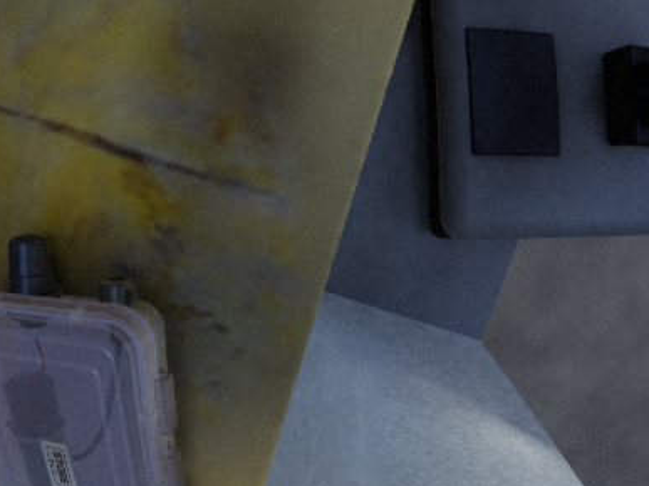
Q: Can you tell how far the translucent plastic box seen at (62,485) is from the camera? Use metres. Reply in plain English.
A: Roughly 0.118 m from the viewpoint.
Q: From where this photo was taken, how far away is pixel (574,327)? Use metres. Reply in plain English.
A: 0.924 m or so.
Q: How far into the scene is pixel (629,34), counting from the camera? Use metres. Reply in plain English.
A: I'd say 0.632 m.
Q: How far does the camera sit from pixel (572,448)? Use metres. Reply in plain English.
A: I'd say 0.976 m.
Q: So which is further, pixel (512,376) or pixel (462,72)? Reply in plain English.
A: I think pixel (512,376).
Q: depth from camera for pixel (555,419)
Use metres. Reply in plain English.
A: It's 0.962 m away.
